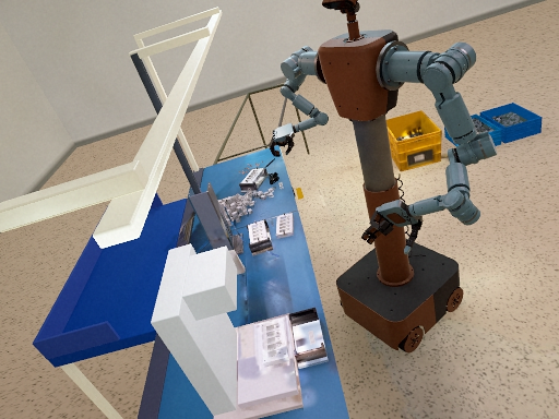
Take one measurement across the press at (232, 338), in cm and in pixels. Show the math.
Physical size ~ 54.6 cm
Endpoints: (173, 248), (282, 412)
Apparent size = sqrt((282 - 173)**2 + (412 - 248)**2) = 197 px
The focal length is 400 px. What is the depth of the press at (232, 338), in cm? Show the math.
Distance from the camera = focal length * physical size / apparent size = 400 * 54.6 / 197 = 110.9 cm
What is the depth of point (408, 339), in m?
1.973
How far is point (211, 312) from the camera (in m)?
1.007
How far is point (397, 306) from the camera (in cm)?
197.1
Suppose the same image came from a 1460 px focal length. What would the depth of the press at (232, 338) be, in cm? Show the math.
Distance from the camera = focal length * physical size / apparent size = 1460 * 54.6 / 197 = 404.6 cm
